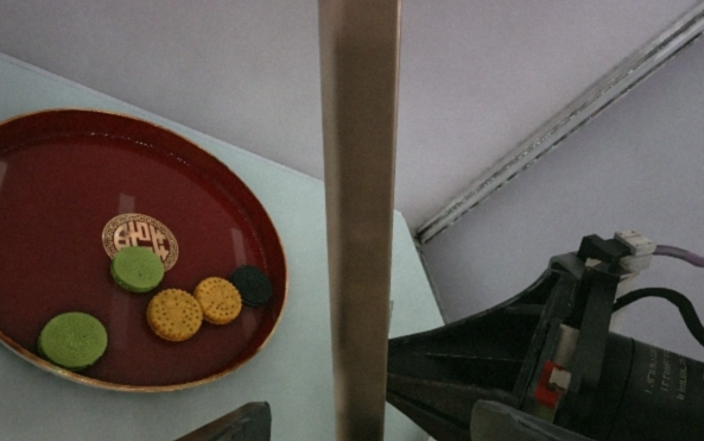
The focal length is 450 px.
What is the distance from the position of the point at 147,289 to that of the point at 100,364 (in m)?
0.077

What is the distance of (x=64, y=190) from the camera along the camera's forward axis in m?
0.413

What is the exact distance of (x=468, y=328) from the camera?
0.760ft

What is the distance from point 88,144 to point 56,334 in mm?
217

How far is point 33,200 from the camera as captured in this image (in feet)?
1.274

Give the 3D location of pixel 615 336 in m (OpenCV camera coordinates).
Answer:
(0.119, 0.053, 0.205)

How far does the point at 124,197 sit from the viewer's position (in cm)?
45.1

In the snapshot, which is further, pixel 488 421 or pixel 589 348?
pixel 589 348

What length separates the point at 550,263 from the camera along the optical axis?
29.7cm

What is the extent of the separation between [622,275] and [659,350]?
79 mm

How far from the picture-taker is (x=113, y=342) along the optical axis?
361 millimetres

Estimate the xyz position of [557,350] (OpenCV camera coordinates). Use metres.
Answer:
(0.087, 0.055, 0.192)

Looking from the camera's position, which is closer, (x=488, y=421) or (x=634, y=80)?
(x=488, y=421)

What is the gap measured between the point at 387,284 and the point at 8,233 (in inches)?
15.31

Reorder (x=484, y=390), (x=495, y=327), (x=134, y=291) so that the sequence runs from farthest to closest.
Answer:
(x=134, y=291), (x=495, y=327), (x=484, y=390)

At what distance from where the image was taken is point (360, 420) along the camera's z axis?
0.110m

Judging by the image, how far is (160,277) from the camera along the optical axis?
413mm
